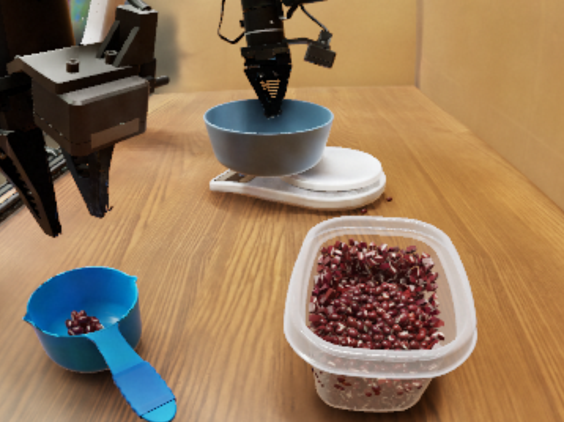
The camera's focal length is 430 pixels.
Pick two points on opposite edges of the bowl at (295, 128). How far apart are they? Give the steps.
Real size ≈ 14.4 cm
Edge pixels: (209, 138), (327, 138)
Size in the image = 327 - 209 = 118 px
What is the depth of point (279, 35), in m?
0.585
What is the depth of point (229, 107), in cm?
60.8
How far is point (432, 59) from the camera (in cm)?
105.0
